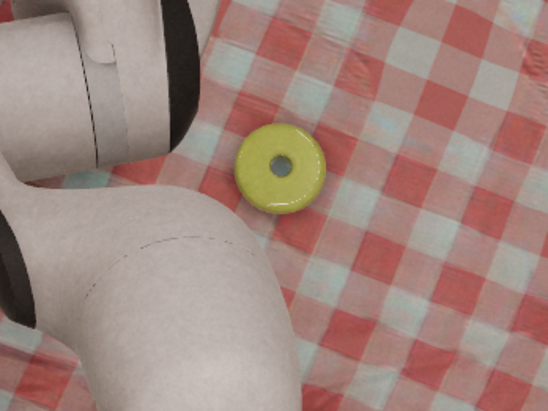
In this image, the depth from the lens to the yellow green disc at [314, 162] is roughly one hundred ninety-two centimetres.
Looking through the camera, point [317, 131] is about one hundred ninety-four centimetres away.
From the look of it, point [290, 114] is one hundred ninety-four centimetres from the camera.
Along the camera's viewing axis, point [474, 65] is one hundred ninety-six centimetres out.
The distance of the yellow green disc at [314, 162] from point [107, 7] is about forty-one centimetres.
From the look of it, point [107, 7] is one hundred fifty-four centimetres from the camera.
